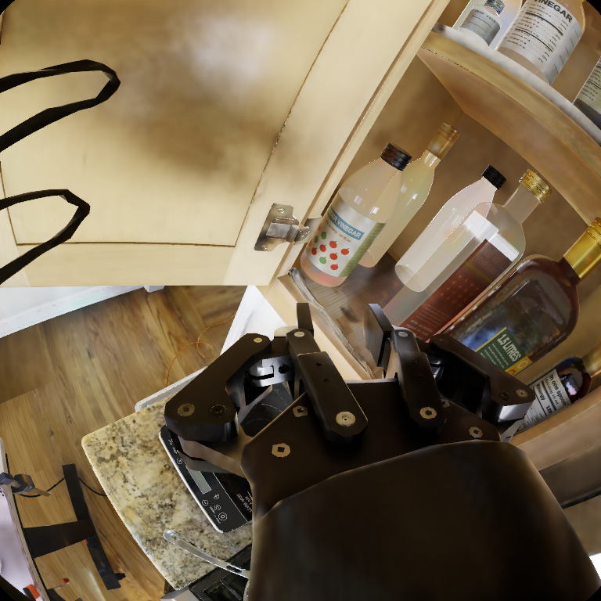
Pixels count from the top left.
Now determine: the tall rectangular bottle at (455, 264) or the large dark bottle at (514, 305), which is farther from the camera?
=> the tall rectangular bottle
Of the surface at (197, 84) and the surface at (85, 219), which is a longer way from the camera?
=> the surface at (85, 219)
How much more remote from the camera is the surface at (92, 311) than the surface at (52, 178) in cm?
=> 140.5 centimetres
